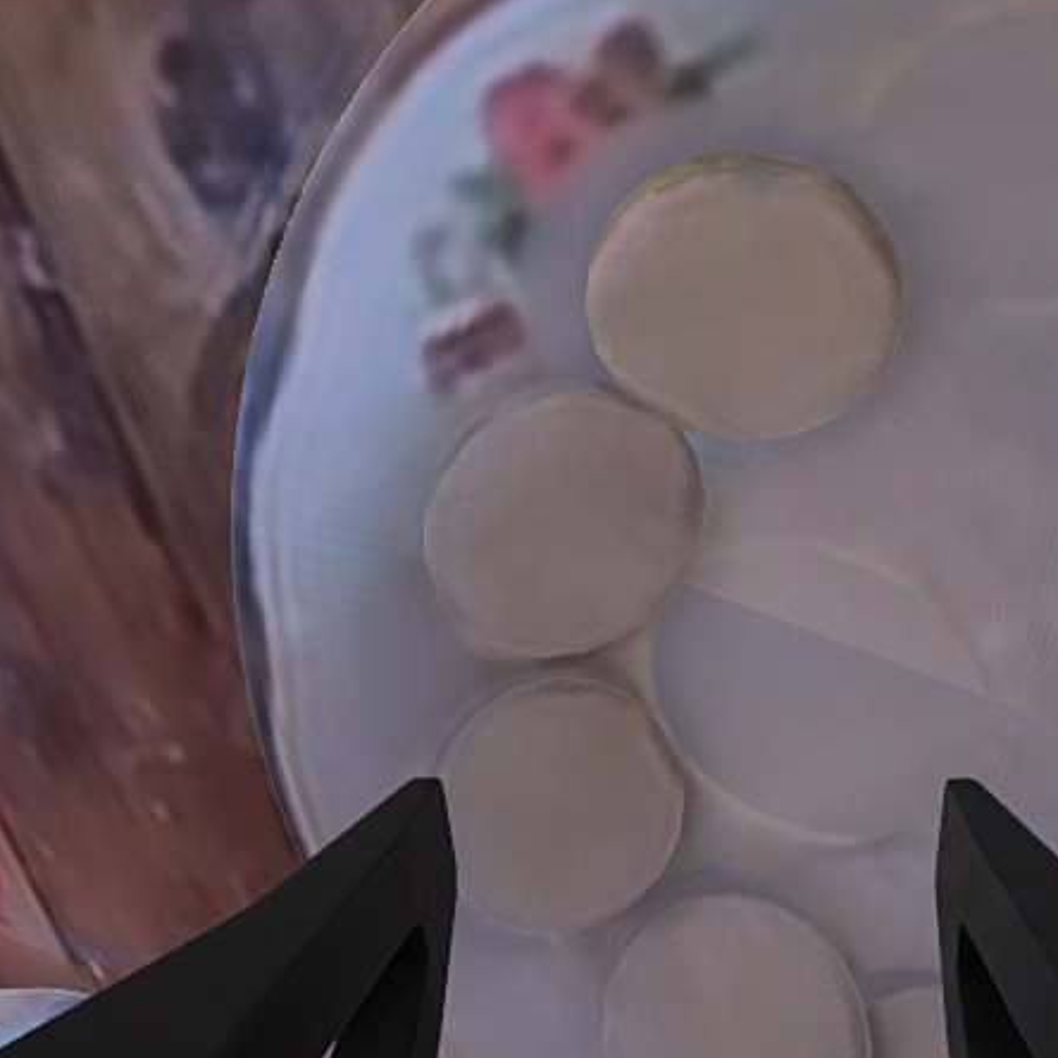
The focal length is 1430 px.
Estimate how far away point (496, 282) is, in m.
0.179
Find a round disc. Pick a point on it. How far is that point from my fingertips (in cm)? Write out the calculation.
Where the fingertips would meet: at (695, 828), depth ≈ 14.4 cm
Round disc: at (711, 313), depth ≈ 17.7 cm
Forward = object depth − fingertip depth = 17.7 − 14.4 = 3.3 cm
Right of the fingertips ≈ 0.1 cm
Down from the fingertips ≈ -6.1 cm
Total distance = √(forward² + right² + down²) = √(3.3² + 0.1² + (-6.1)²) = 6.9 cm
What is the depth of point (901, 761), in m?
0.213
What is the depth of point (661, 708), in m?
0.227
